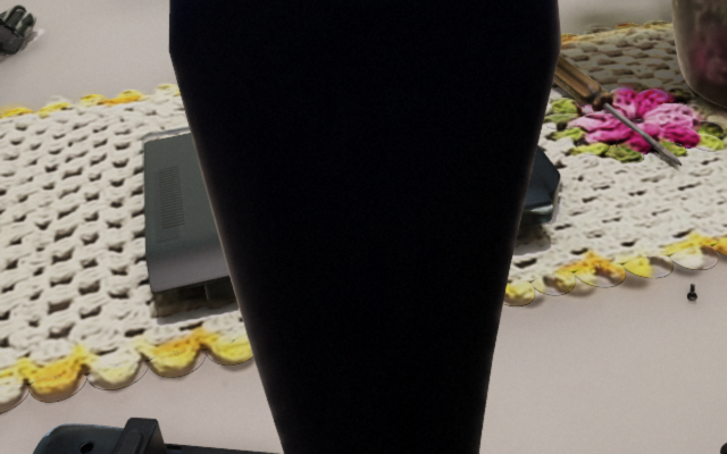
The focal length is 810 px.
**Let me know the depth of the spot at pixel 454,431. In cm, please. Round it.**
The spot at pixel 454,431 sits about 7 centimeters away.

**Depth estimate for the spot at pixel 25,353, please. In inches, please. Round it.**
I'd estimate 15 inches.

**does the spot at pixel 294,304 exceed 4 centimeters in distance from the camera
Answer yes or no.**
Yes.

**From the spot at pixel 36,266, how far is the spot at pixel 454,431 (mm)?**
~411 millimeters

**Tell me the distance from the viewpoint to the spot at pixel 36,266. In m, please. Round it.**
Around 0.44 meters.

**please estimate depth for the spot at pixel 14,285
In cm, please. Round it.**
43 centimeters.

